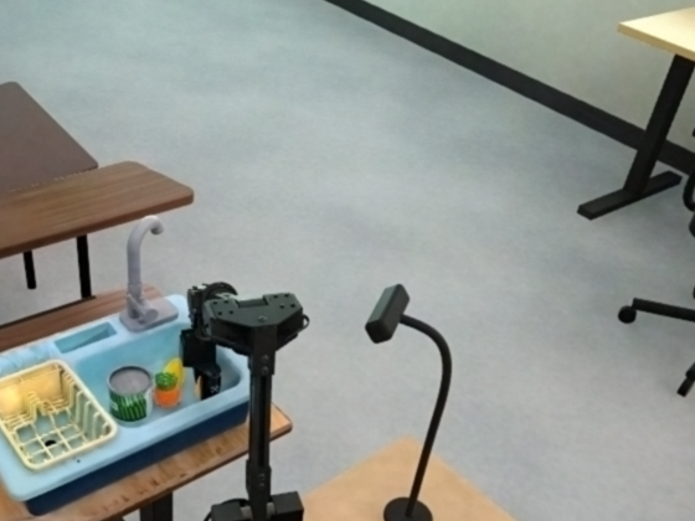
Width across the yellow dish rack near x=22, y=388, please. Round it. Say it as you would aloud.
Thirteen centimetres

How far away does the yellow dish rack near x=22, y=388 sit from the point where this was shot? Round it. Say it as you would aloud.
One hundred sixteen centimetres

